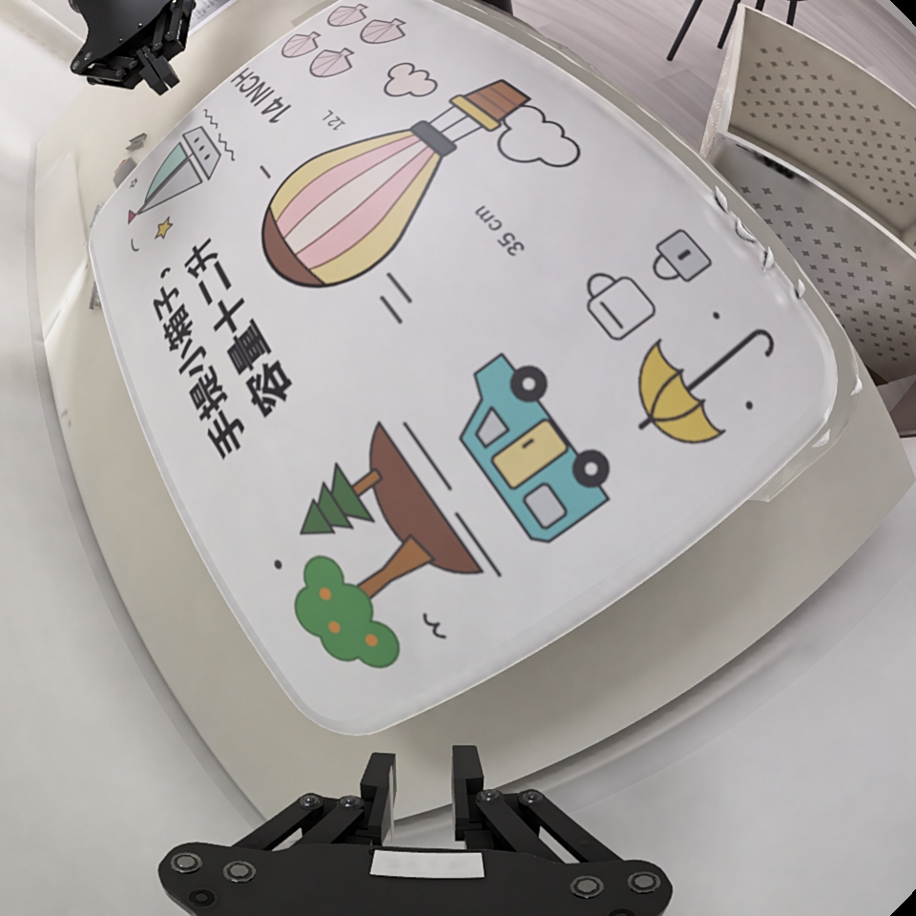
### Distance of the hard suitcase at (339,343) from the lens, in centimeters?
15.1

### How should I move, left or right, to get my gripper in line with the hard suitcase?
left

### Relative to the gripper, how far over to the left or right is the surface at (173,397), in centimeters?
left by 11.3

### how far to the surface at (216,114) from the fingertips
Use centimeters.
32.1

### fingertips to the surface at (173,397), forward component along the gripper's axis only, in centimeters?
3.9

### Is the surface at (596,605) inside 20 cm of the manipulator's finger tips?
yes

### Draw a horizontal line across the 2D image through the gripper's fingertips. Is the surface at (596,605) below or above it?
above

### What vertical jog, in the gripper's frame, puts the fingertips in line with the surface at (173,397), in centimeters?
up by 12.8

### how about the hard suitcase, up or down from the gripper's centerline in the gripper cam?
up

